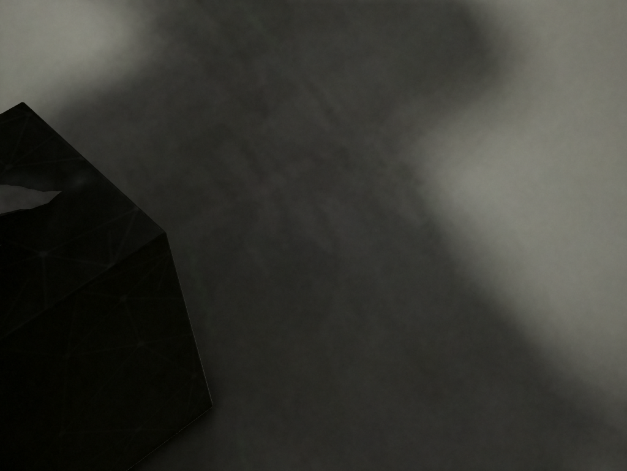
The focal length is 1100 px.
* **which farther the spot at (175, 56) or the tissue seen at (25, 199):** The spot at (175, 56).
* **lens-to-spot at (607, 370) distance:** 51 cm.
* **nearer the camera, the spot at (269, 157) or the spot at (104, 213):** The spot at (104, 213).
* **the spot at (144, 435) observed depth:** 49 cm.
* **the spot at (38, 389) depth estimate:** 42 cm.
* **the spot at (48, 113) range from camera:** 67 cm.
